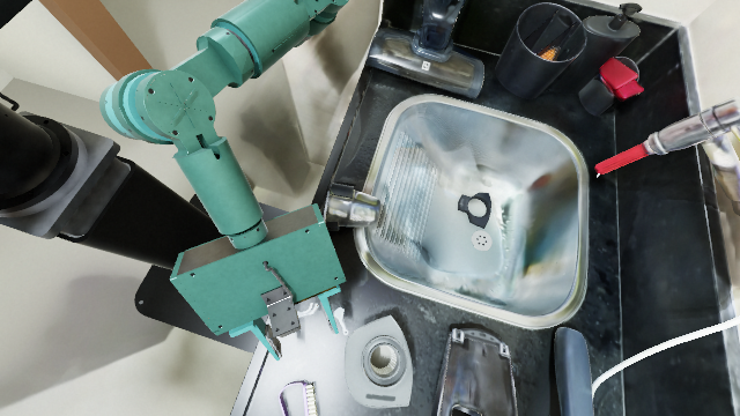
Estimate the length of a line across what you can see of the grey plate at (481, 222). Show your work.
True span ≈ 8.5 cm
Opposite edges: (460, 210), (491, 210)
Span in the image = 491 - 460 = 31 px
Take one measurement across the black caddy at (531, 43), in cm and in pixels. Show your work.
True span ≈ 13.3 cm
Opposite edges: (514, 26), (561, 72)
Span in the image = √((561 - 514)² + (72 - 26)²) = 66 px
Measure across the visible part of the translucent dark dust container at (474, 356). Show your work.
True span ≈ 10.3 cm
Opposite edges: (440, 372), (513, 372)
Span in the image = 513 - 440 = 73 px
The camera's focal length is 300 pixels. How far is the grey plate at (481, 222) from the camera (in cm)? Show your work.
Distance from the camera = focal length × true span / span in the image = 300 × 8.5 / 31 = 82.3 cm
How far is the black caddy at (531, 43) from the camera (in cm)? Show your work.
Distance from the camera = focal length × true span / span in the image = 300 × 13.3 / 66 = 60.5 cm
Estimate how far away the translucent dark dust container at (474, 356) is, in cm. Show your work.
Distance from the camera = focal length × true span / span in the image = 300 × 10.3 / 73 = 42.3 cm
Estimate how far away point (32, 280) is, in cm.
129.6
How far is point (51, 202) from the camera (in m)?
0.37
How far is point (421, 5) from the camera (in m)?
0.67
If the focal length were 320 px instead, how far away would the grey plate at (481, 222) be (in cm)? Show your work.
Distance from the camera = focal length × true span / span in the image = 320 × 8.5 / 31 = 87.7 cm
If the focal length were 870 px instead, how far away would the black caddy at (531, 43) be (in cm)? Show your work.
Distance from the camera = focal length × true span / span in the image = 870 × 13.3 / 66 = 175.3 cm
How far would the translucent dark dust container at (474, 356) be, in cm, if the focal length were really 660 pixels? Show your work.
Distance from the camera = focal length × true span / span in the image = 660 × 10.3 / 73 = 93.1 cm
